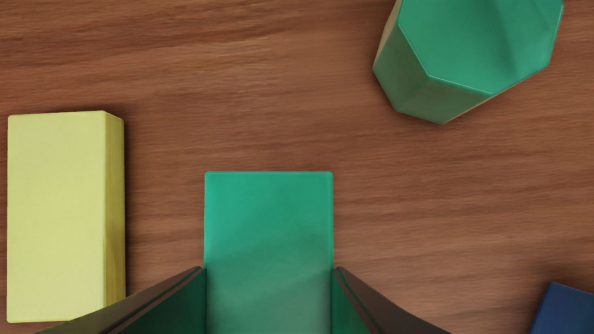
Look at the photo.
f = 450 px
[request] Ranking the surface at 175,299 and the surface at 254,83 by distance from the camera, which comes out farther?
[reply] The surface at 254,83.
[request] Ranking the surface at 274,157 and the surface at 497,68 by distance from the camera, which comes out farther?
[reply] The surface at 274,157.
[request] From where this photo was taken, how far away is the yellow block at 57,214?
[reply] 13.0 cm.
